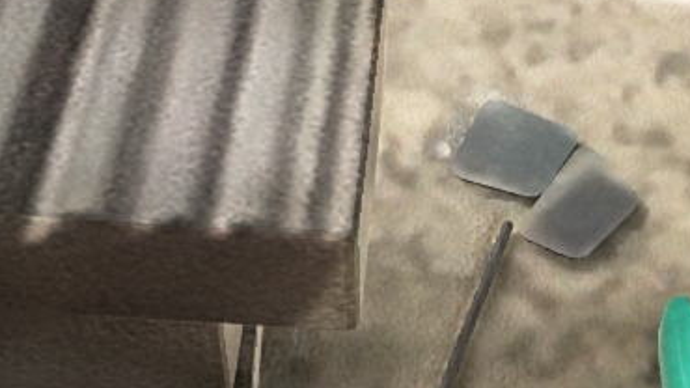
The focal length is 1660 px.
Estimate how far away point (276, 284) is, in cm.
26.2
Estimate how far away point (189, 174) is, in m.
0.258
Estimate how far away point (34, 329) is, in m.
0.284
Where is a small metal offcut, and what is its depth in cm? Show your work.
Position in the image: (506, 157)
Endpoints: (466, 134), (559, 171)
Size in pixels = √((559 − 466)² + (171 − 134)²) = 100 px
Physical size ≈ 2.2 cm
Depth = focal length × physical size ÷ size in pixels = 1660 × 2.2 ÷ 100 = 36.5 cm
